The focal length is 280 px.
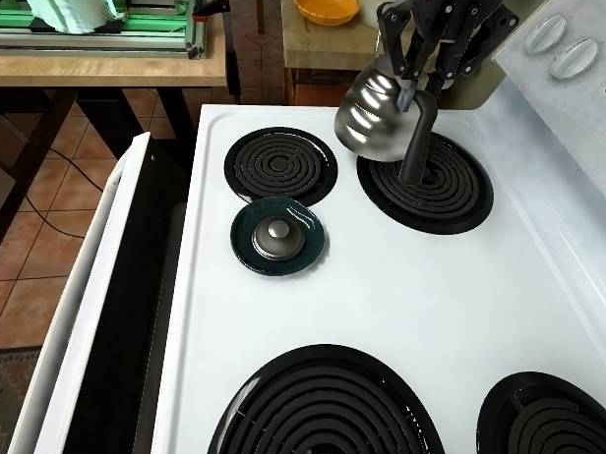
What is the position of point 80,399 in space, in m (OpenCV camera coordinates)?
(-0.278, 0.216, 0.355)

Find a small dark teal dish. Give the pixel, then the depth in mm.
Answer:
[257, 264], 374 mm

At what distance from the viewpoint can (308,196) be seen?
18.15 inches

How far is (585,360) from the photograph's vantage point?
352 mm

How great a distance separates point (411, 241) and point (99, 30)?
776mm

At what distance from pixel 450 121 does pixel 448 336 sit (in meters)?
0.448

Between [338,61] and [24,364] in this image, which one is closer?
[338,61]

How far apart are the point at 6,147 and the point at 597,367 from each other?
2062mm

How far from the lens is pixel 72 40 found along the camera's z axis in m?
0.594

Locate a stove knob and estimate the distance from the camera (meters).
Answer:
[538, 37], 0.414 meters

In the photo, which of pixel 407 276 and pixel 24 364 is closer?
pixel 407 276

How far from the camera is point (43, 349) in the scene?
0.410 metres

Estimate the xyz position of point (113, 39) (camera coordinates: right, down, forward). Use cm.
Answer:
(-40.7, -40.5, 60.4)

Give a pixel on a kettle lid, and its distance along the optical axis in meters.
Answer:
(272, 237), 0.389 meters

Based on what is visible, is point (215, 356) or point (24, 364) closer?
point (215, 356)

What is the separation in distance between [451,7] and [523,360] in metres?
0.406

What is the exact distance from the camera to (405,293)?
0.380 metres

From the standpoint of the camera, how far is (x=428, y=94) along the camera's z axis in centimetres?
30.5

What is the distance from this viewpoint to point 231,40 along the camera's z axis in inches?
28.33

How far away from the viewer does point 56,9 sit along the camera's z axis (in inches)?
22.19
